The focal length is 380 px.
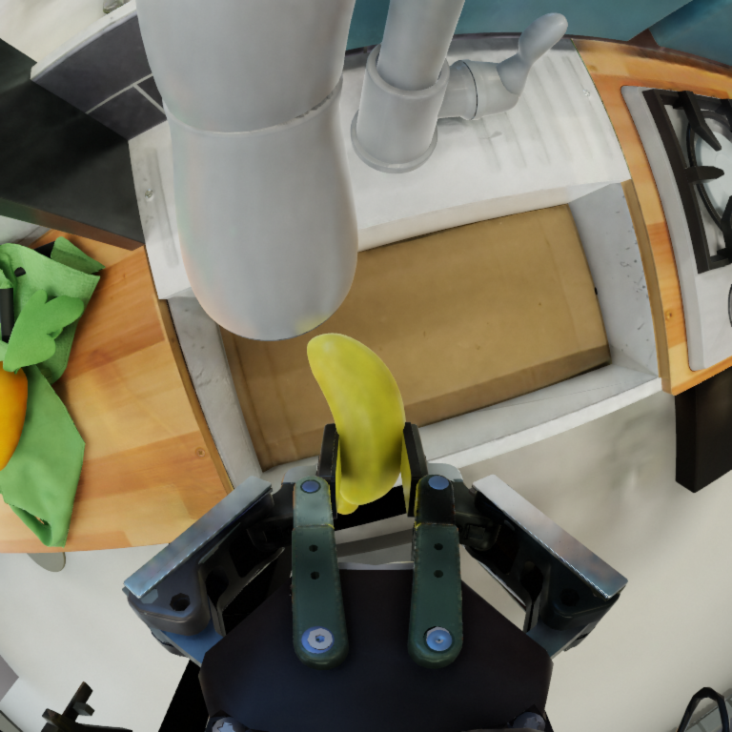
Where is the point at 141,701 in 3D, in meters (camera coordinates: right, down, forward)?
(-1.014, 1.514, 1.023)

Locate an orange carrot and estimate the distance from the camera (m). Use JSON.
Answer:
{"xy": [37, 348], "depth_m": 0.171}

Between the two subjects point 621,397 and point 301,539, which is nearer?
point 301,539

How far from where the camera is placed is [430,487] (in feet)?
0.385

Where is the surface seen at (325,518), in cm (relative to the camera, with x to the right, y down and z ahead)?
(-1.2, 4.5, 10.6)

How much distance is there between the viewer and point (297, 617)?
7.2 centimetres

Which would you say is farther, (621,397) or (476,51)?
(621,397)

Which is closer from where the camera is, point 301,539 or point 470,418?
point 301,539

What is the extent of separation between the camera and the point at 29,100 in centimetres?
9.3

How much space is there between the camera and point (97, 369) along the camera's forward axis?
0.213m

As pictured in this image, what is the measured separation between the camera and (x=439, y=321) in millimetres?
300

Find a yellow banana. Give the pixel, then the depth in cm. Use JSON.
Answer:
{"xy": [372, 475], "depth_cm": 15.1}

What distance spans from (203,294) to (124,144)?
0.713 ft

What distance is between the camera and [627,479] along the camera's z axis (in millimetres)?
850

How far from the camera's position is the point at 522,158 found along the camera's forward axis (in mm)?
196

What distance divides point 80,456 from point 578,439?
957mm

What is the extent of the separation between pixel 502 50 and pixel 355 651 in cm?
31.3

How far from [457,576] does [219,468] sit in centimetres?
19.0

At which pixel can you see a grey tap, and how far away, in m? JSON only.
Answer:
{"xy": [493, 86], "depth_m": 0.135}

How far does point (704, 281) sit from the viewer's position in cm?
19.3
